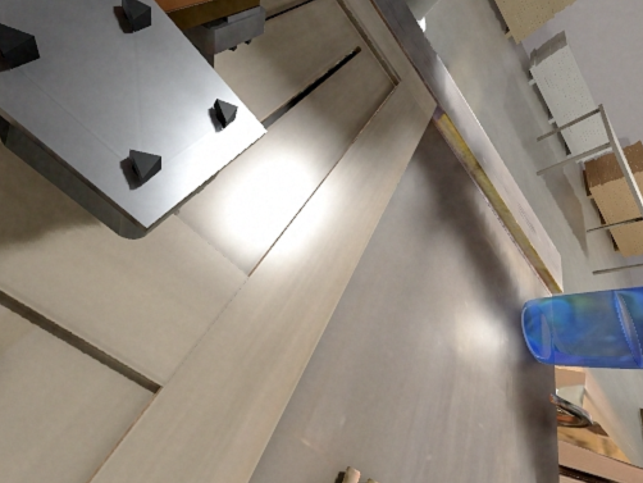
Out of the surface at (219, 360) and the surface at (534, 397), closest to the camera is the surface at (219, 360).
Looking through the camera, the surface at (246, 196) is about 0.17 m away.
Of the surface at (469, 291) and the surface at (383, 147), the one farther from the camera is the surface at (469, 291).
